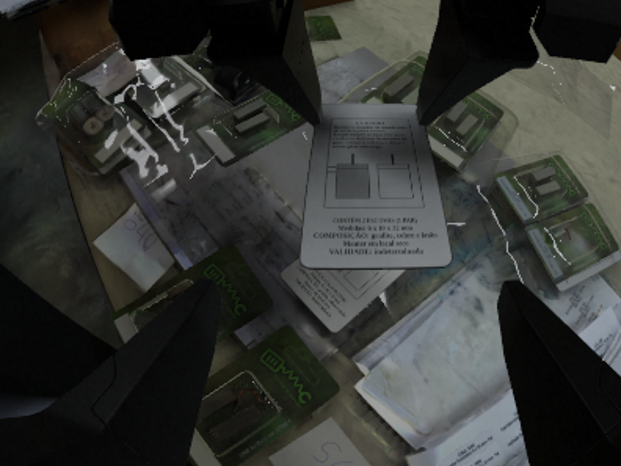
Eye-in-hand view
1. Give me the difference in range between point [585, 316] and the green blister card @ [253, 407], the first being farther. Write numbers in words.
Five centimetres
2. Compared with point [560, 399], is point [248, 327] farther from the camera? Answer yes or no.
Yes
3. Does point [411, 123] fall at a range of less than 9.6 centimetres from the camera? Answer yes or no.
No
4. I'm trying to figure out if point [358, 156] or point [306, 432] is closer to the camera. Which?
Point [358, 156]
5. Say the depth of point [22, 275]. Write numbers in words.
One hundred twenty-four centimetres
